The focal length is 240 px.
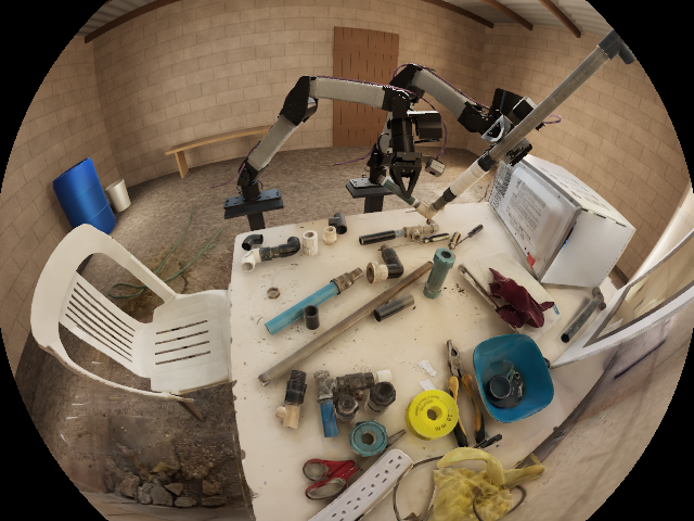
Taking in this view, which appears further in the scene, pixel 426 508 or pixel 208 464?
pixel 208 464

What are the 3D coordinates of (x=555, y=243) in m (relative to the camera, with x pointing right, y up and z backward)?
(0.528, 0.043, -0.456)

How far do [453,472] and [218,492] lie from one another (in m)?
1.002

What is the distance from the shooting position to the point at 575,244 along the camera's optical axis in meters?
0.425

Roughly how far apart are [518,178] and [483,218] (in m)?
0.222

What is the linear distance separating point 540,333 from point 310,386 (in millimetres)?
484

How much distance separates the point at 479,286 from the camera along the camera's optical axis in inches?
19.71

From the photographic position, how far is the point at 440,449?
0.284 metres

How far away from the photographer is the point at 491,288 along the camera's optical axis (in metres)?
0.478

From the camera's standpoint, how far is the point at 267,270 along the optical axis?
1.875 feet

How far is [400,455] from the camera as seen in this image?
26.3 cm

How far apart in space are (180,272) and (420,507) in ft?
5.826

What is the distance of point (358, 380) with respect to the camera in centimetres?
35.3

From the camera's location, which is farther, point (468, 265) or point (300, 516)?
point (468, 265)

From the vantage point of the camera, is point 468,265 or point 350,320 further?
point 468,265

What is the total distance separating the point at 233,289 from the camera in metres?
0.523

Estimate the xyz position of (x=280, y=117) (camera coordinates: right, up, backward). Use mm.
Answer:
(-175, 373, -546)
